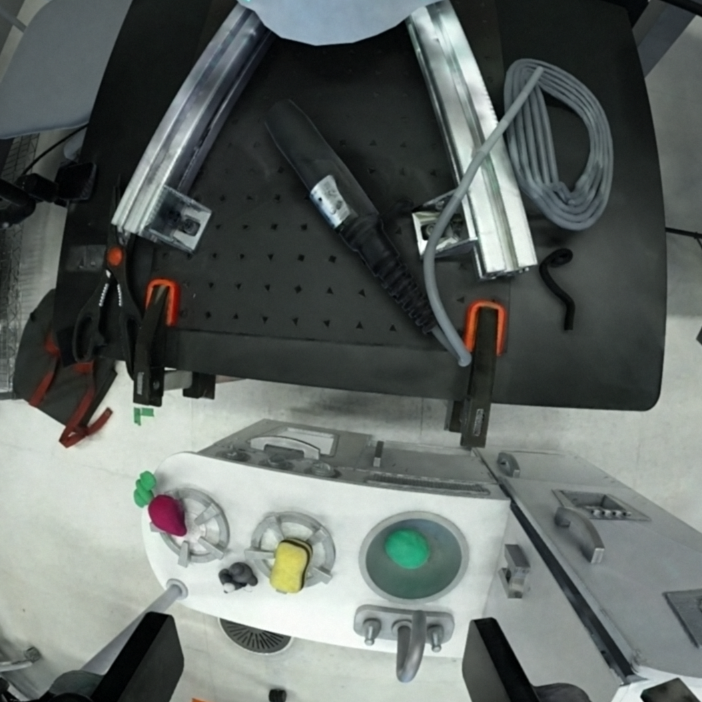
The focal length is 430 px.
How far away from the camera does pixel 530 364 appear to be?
0.32 metres

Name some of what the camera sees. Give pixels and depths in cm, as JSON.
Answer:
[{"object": "yellow sponge cake plushy", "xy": [287, 576], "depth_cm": 53.5}, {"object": "gray plushy", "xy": [241, 569], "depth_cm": 58.2}, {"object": "green plushy", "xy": [412, 549], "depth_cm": 59.0}, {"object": "toy fridge door", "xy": [644, 591], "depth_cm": 28.0}, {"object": "black scissors", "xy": [122, 241], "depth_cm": 35.6}, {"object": "black cylindrical handle", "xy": [364, 220], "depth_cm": 29.3}]

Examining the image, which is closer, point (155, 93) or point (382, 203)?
point (382, 203)

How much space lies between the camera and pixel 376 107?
12.76 inches

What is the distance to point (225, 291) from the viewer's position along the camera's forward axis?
339mm

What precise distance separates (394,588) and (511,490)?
0.786 ft

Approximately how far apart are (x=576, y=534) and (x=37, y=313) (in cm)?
133.3

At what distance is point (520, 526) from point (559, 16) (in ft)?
1.99

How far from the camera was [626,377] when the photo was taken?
1.020 ft

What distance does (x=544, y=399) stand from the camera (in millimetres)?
321

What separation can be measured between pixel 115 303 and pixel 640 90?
0.56 metres

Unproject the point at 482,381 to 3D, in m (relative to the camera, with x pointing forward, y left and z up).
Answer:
(0.282, -0.089, -0.021)

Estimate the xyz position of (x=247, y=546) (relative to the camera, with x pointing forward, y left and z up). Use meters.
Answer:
(0.617, 0.161, -0.311)

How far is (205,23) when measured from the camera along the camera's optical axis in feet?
1.13

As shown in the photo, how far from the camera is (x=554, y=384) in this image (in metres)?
0.32

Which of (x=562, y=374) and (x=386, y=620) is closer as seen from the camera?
(x=562, y=374)

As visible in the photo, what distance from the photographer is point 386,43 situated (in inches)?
12.69
